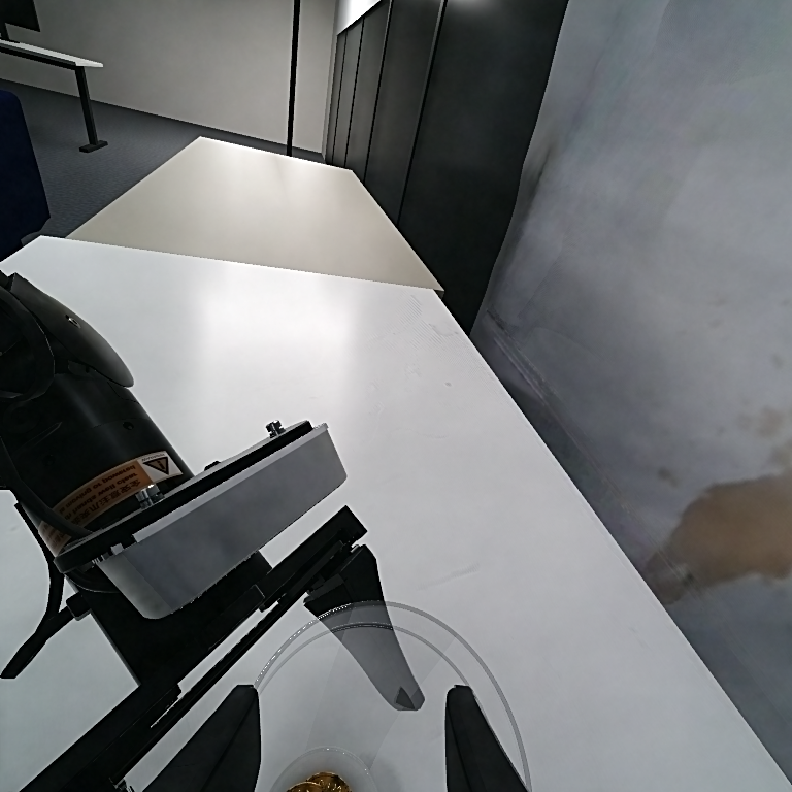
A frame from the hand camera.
the spot at pixel 236,605 side-to-side offset from the gripper axis (cm):
5 left
remaining fingertip advance to the spot at pixel 323,470 (cm):
5
the spot at pixel 67,731 fingertip range (cm):
22
